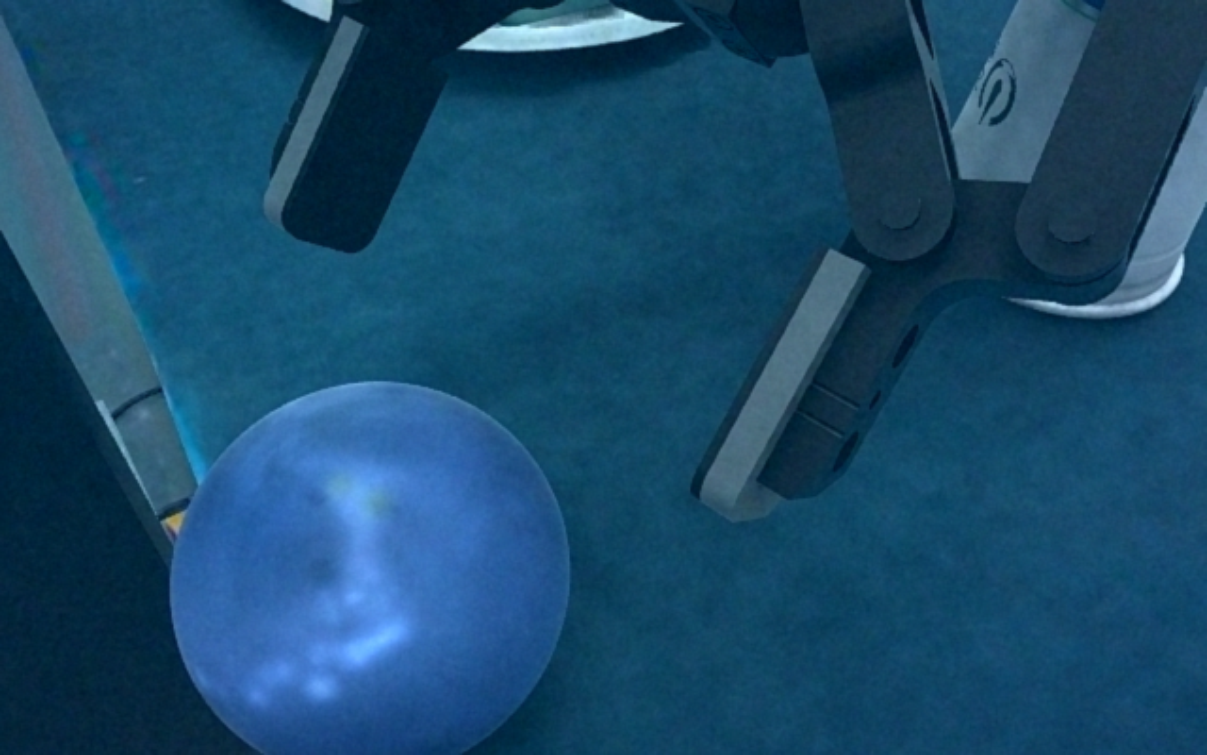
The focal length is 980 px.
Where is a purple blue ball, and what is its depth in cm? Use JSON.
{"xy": [430, 635], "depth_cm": 13.2}
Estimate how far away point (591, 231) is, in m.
0.266
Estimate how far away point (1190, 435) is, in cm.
22.9
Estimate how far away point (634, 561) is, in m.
0.200
